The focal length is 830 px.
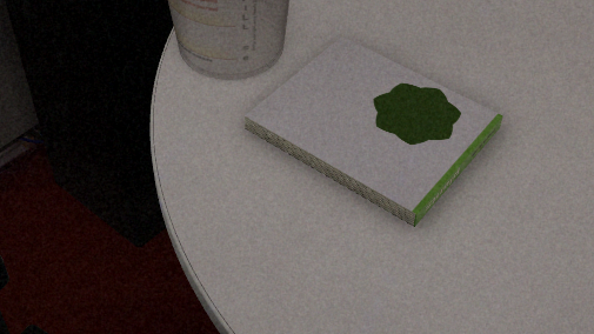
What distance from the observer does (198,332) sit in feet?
4.10

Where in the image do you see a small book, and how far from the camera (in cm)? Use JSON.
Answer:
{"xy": [382, 127], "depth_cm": 47.9}

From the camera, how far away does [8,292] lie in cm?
129.3

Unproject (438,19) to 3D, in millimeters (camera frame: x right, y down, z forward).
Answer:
(98, -102, 568)

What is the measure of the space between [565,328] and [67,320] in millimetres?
988

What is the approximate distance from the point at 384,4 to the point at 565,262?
0.24 metres

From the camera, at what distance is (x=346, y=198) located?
1.497 feet

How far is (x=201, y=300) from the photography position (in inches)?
16.52

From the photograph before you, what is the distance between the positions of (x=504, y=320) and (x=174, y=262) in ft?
3.20

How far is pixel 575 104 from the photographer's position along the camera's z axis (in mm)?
512

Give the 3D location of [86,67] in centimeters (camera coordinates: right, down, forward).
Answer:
(-27.4, -13.1, 110.5)

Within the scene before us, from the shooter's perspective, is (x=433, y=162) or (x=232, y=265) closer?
(x=232, y=265)

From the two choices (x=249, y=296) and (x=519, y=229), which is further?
(x=519, y=229)

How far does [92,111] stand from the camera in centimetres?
116.9

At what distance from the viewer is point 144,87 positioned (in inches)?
45.21

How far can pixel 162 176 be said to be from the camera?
46.5cm

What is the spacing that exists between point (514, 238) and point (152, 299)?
92.5 cm
